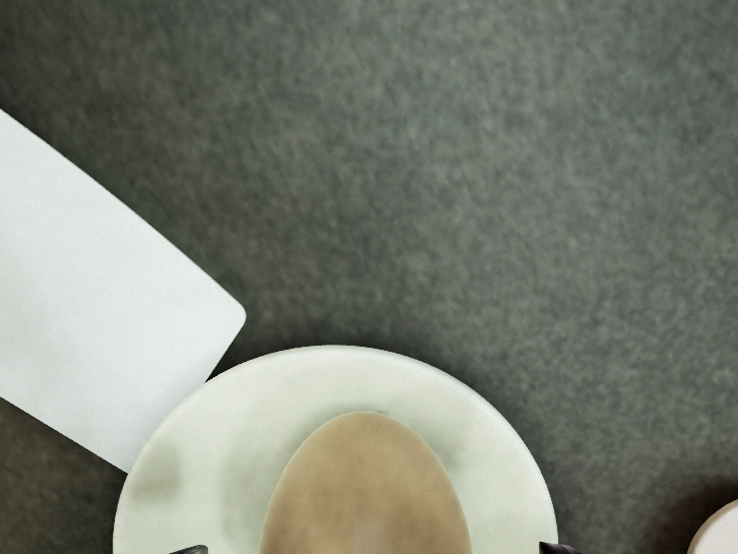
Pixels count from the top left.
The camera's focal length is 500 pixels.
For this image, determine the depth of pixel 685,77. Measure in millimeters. Maybe 107 mm.
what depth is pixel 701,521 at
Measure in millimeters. 126 mm or so.
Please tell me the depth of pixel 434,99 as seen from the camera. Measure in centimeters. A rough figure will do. It's roughly 11 cm from the lens.
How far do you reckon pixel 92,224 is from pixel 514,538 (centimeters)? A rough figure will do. They're about 12 cm apart.
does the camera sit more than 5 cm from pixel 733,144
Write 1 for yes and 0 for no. 1
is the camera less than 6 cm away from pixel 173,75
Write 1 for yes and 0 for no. 0
